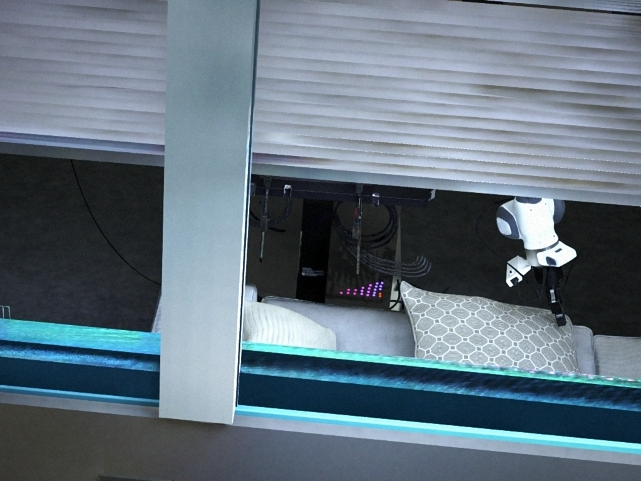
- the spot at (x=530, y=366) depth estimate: 4.26 metres
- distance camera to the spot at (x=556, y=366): 4.30 metres
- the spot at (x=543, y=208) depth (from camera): 4.31 metres
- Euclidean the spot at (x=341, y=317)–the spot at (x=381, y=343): 0.15 metres
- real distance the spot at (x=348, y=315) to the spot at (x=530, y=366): 0.56 metres
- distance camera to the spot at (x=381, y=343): 4.50 metres
